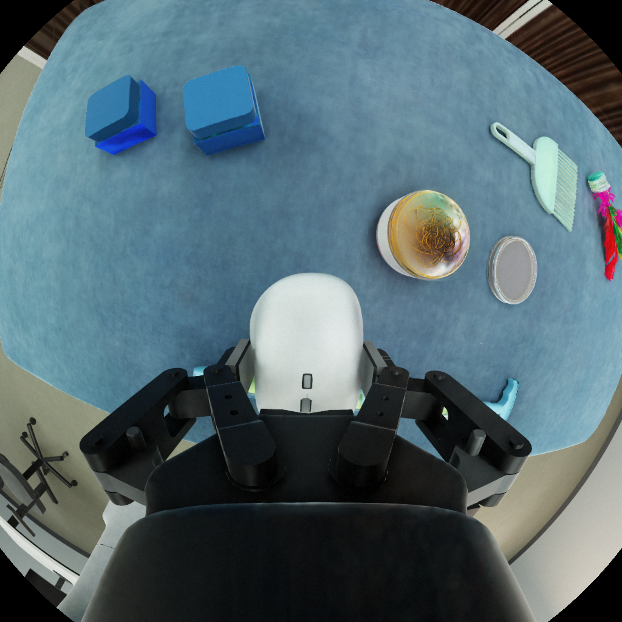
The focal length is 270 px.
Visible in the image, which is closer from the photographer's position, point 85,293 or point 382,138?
point 382,138

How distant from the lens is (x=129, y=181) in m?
0.227

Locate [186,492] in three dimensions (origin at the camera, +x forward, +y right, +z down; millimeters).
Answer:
(47, -28, 42)

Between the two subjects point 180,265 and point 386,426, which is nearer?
point 386,426

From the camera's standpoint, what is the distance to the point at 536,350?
0.294 meters

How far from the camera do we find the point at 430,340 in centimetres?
28.0

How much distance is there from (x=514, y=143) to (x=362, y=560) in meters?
0.394

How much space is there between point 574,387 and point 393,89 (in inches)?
22.64

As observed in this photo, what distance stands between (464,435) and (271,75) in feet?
1.110

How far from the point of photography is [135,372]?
275 millimetres

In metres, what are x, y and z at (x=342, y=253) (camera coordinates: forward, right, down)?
(0.256, 0.030, -0.056)

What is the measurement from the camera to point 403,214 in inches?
7.74

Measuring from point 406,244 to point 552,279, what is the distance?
27.5 centimetres

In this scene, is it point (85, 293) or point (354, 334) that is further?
point (85, 293)

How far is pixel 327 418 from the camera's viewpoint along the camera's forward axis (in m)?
0.080

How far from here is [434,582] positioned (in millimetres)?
14

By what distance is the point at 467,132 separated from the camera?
0.749ft
